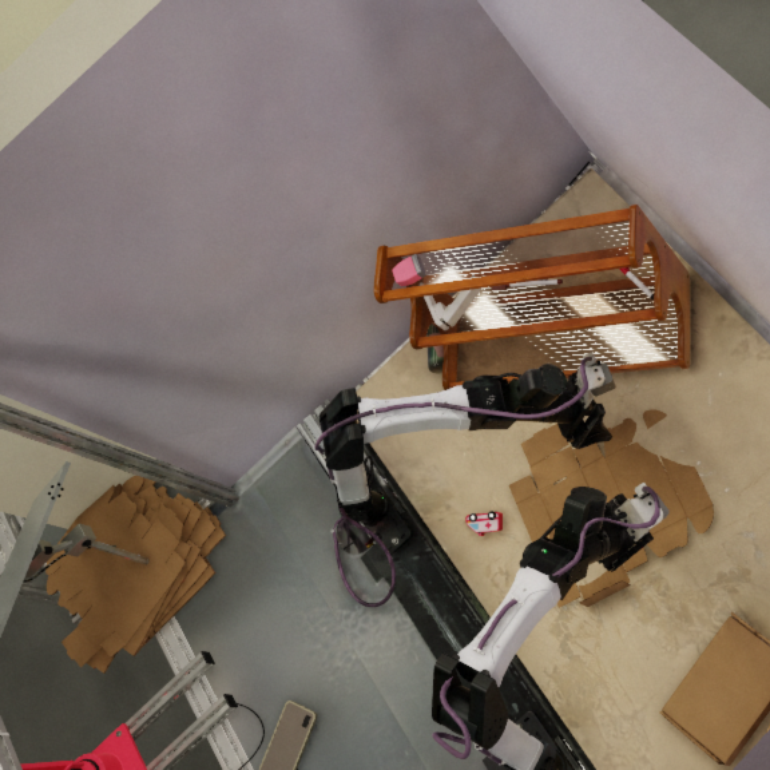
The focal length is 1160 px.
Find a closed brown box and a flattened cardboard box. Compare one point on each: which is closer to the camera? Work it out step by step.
Closed brown box: pixel (699, 710), depth ~ 188.0 cm
Flattened cardboard box: pixel (186, 598), depth ~ 241.3 cm
Compare the depths: 188.0 < 241.3
Answer: closed brown box
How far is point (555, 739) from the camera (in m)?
2.00
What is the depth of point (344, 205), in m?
2.09
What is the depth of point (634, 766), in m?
1.93
